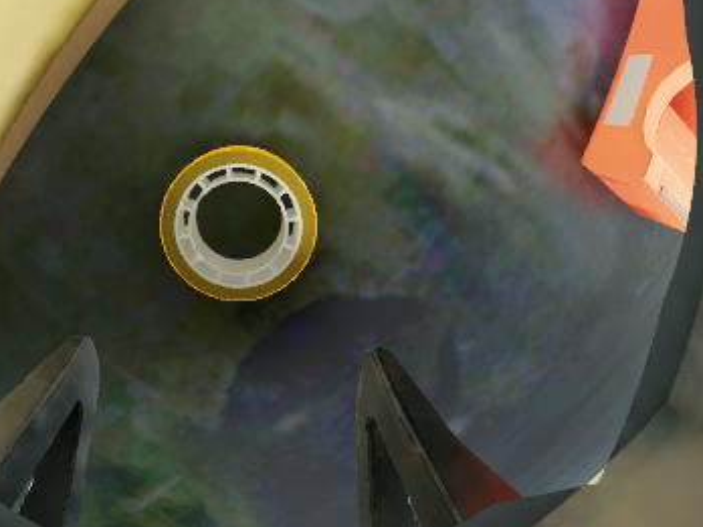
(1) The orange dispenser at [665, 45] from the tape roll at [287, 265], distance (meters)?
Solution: 0.146 m
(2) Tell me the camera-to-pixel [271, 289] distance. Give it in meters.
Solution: 0.129 m
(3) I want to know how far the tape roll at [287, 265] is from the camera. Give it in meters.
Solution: 0.128 m
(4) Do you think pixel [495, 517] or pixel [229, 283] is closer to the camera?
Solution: pixel [495, 517]
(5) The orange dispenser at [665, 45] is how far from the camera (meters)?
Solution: 0.124 m
